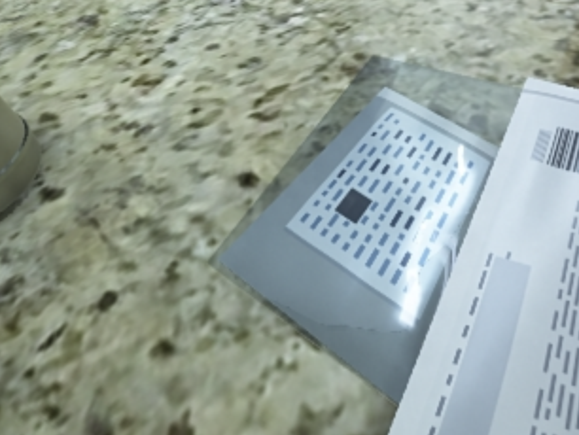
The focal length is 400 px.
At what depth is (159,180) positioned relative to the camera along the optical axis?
0.137 m

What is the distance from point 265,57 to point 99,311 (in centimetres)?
11.6

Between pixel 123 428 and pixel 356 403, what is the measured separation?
4.9 cm

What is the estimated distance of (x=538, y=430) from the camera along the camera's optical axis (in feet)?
0.214

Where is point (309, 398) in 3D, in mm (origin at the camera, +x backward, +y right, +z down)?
(-86, 6, 37)

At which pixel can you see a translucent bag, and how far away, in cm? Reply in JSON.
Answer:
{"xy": [362, 284], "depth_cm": 9.2}

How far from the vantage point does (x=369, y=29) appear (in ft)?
0.556

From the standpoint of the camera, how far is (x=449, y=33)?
157 millimetres

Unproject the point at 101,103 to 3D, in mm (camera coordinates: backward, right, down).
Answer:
(-172, -73, -48)

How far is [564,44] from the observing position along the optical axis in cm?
13.8

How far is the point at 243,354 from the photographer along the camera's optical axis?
0.313ft

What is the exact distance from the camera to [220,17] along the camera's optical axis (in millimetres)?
201

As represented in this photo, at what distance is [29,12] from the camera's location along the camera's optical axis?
0.806 ft
